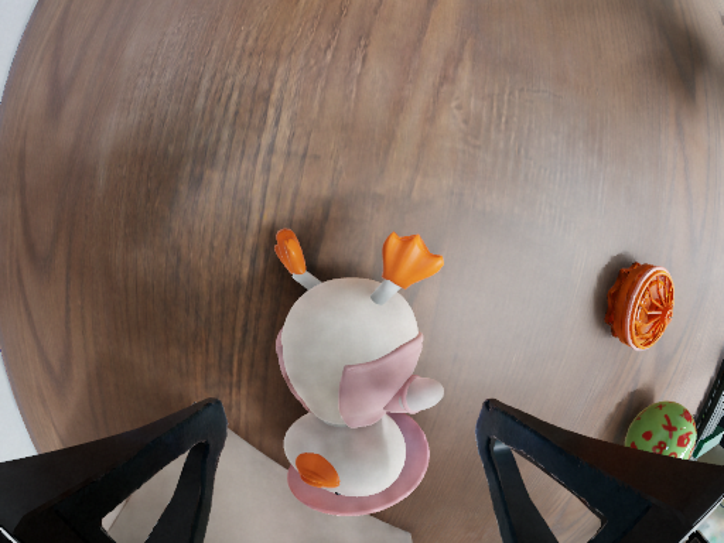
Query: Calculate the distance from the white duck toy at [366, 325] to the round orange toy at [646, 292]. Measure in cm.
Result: Roughly 15.9 cm.
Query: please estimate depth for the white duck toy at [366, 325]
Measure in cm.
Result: Roughly 9.3 cm.
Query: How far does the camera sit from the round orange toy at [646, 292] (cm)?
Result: Roughly 12.2 cm.
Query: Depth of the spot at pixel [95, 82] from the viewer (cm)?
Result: Roughly 10.9 cm.
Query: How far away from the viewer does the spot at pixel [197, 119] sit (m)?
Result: Roughly 0.119 m.
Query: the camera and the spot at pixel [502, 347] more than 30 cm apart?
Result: No.
